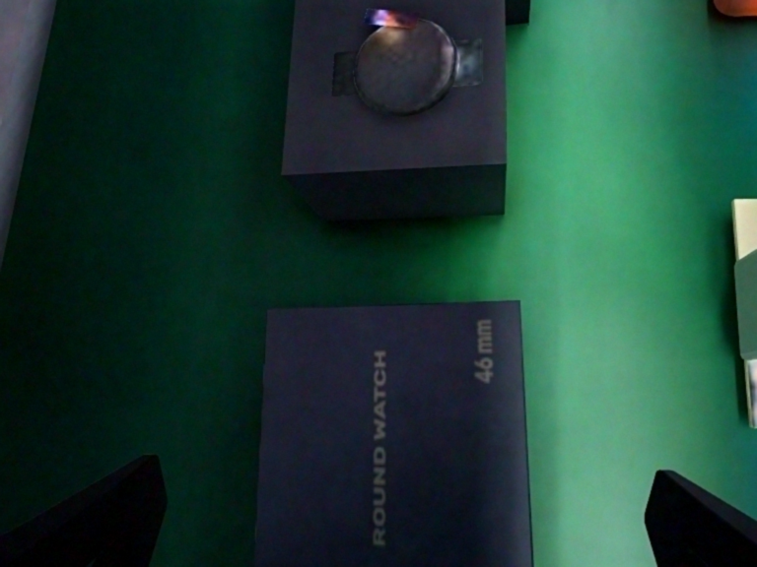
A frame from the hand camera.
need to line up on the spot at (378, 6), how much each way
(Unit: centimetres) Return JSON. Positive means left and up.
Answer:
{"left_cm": 1.2, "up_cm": 9.6}
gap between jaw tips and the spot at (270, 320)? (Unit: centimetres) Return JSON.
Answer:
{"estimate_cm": 10.9}
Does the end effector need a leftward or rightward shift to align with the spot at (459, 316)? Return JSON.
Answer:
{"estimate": "right"}
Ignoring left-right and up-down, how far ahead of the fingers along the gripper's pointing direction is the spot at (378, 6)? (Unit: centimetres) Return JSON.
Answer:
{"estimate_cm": 17.2}
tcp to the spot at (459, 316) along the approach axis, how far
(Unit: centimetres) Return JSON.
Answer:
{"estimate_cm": 8.6}
